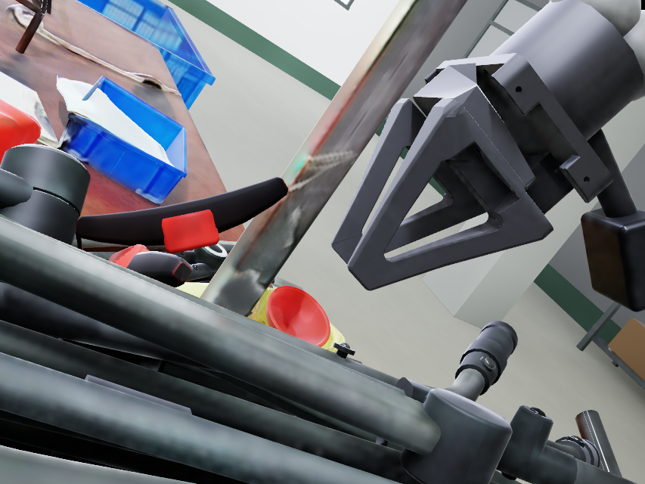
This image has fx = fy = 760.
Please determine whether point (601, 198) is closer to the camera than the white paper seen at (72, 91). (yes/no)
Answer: yes
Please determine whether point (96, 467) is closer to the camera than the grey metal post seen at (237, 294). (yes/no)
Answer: yes
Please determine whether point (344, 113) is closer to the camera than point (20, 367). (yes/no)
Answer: no
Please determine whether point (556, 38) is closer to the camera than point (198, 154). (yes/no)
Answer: yes
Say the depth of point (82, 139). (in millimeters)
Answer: 1336
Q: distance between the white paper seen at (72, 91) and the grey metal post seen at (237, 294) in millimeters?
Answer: 969
